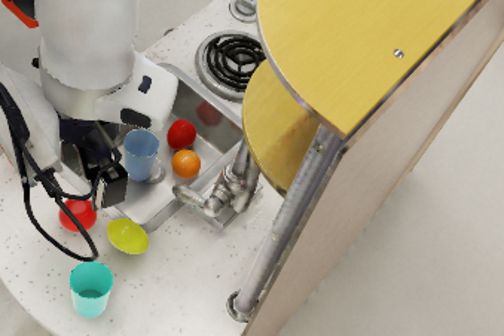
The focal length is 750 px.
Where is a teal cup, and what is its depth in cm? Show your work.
Pixel: (86, 293)
Opposite edges: (71, 289), (111, 289)
Span in pixels = 111 - 71 = 40 px
Real span: about 4.7 cm
Depth = focal length * real span / span in pixels = 750 * 4.7 / 40 = 88.1 cm
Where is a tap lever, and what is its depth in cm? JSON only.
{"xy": [211, 208], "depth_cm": 96.2}
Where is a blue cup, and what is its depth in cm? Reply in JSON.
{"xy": [140, 170], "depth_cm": 105.6}
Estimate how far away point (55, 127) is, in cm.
72.6
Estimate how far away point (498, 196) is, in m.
1.942
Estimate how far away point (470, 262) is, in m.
1.821
